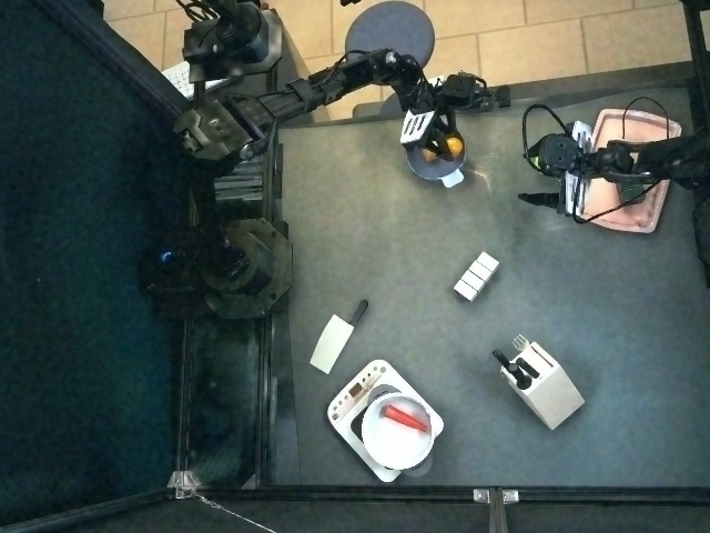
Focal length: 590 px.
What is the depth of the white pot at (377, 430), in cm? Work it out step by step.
Real span ≈ 12.6 cm
Edge pixels: (391, 468), (408, 394)
Apparent span = √((408 − 391)² + (468 − 394)²) = 76 px
Distance = focal length × real span / apparent span = 590 × 12.6 / 76 = 97.8 cm
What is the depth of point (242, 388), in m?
1.18
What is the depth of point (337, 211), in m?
1.22
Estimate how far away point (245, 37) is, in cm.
124.2
